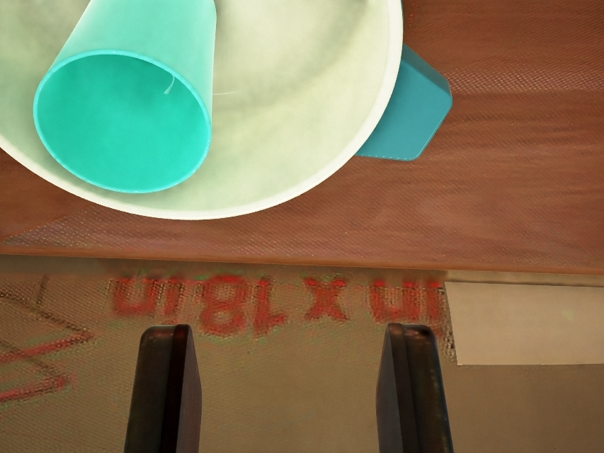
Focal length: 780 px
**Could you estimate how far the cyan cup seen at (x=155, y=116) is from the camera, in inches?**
Somewhere near 9.7 inches.

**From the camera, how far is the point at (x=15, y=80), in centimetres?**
Close to 23.8 centimetres.

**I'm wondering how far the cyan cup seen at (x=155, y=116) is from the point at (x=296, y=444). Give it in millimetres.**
roughly 156 millimetres

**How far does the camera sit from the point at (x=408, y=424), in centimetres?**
It's 10.1 centimetres away.

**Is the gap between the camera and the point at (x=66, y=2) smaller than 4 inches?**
no

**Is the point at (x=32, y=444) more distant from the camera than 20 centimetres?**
yes

